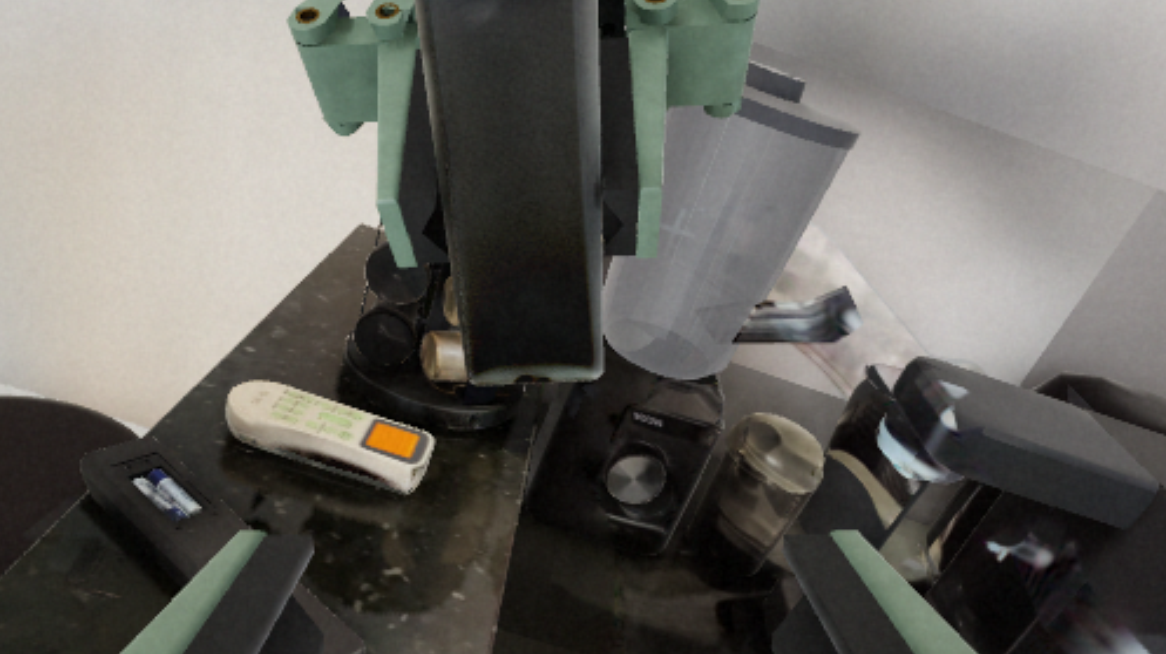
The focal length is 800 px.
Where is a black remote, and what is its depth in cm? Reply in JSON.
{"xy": [109, 479], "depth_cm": 46.5}
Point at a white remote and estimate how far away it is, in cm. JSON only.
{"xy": [261, 416], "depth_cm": 54.6}
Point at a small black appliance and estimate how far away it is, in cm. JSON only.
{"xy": [658, 432], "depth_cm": 79.0}
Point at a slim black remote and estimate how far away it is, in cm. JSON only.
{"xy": [496, 43], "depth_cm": 14.9}
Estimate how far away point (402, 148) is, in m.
0.179
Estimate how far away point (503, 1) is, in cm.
14.4
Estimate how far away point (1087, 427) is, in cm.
68.5
